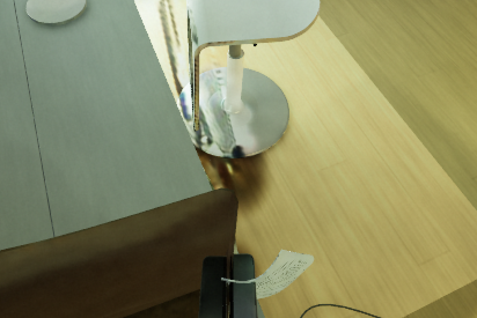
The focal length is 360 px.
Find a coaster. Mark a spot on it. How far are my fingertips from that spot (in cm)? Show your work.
Where the fingertips would meet: at (228, 274), depth ≈ 11.7 cm
Coaster: at (43, 10), depth ≈ 71.4 cm
Forward = object depth - fingertip depth = 71.4 - 11.7 = 59.7 cm
Right of the fingertips ≈ -36.5 cm
Down from the fingertips ≈ -33.9 cm
Distance = √(forward² + right² + down²) = √(59.7² + (-36.5)² + (-33.9)²) = 77.8 cm
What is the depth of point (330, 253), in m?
1.296
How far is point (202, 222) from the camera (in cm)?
13.3
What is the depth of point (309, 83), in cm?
168.7
